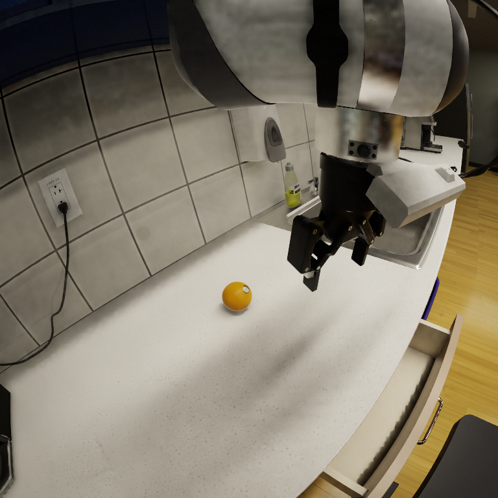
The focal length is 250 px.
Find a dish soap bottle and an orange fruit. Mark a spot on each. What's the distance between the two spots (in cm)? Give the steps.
Dish soap bottle: pixel (290, 187), depth ~ 84.2 cm
Orange fruit: pixel (236, 297), depth ~ 46.8 cm
Difference across the image ~ 35.1 cm
Depth difference = 84.2 - 46.8 = 37.4 cm
Distance = sqrt(difference across the image**2 + depth difference**2) = sqrt(35.1**2 + 37.4**2) = 51.3 cm
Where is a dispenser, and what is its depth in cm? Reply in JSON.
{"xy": [270, 145], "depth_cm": 70.2}
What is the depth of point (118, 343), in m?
0.463
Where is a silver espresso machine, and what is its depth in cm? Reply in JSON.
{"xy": [412, 137], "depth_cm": 142.1}
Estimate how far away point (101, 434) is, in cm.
27.8
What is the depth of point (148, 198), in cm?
61.0
